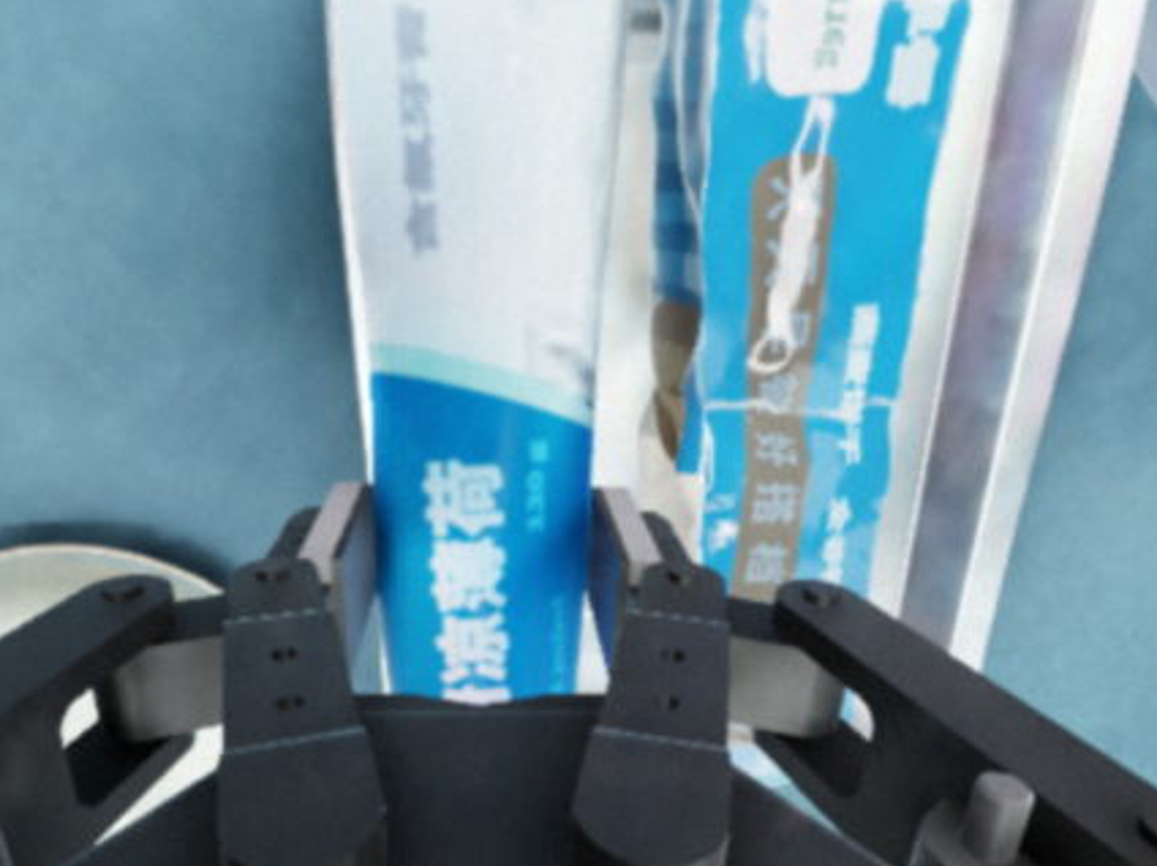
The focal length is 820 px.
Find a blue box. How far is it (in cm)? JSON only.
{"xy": [828, 9], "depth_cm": 15.1}
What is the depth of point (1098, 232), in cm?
22.0
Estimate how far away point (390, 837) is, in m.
0.069
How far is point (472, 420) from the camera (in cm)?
14.0
